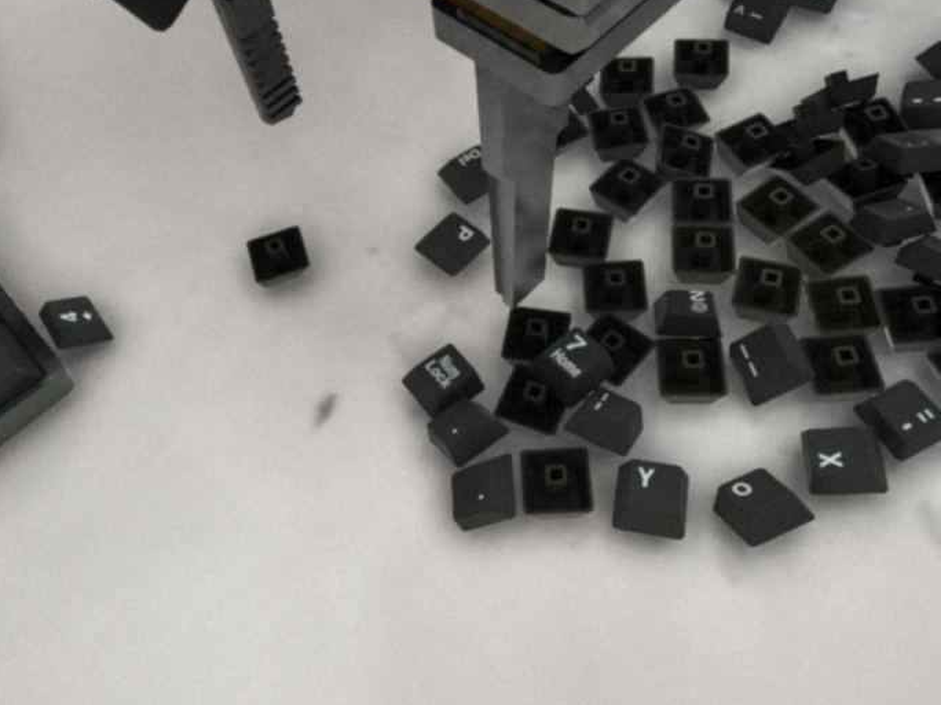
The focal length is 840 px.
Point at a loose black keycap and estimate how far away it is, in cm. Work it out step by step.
Location: (451, 248)
Endpoints: (434, 263), (473, 224)
Size in the image = √((473 − 434)² + (263 − 224)²) = 55 px
Real size ≈ 1.7 cm
Depth = focal length × real size ÷ size in the image = 840 × 1.7 ÷ 55 = 26.0 cm
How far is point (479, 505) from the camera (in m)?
0.221
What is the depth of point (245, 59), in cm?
23.7
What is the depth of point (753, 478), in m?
0.219
